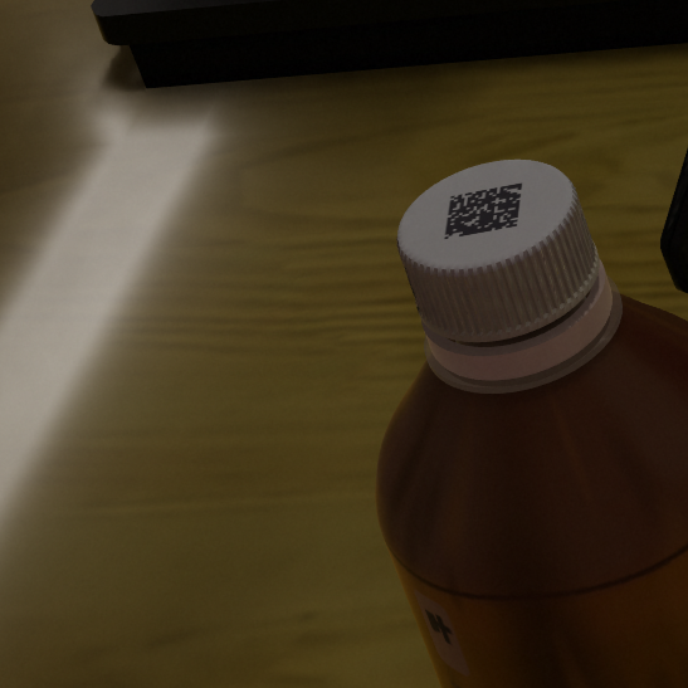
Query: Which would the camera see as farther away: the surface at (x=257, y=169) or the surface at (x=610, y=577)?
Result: the surface at (x=257, y=169)
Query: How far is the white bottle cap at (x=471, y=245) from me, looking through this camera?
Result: 48.7 cm
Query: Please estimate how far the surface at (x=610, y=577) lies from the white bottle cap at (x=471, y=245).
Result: 5.6 cm
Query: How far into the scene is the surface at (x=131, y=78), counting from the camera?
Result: 94.6 cm
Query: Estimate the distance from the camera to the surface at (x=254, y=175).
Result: 88.3 cm
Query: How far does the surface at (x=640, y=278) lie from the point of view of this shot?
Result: 79.0 cm
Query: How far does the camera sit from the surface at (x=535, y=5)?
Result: 87.2 cm
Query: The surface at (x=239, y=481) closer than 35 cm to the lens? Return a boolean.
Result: false
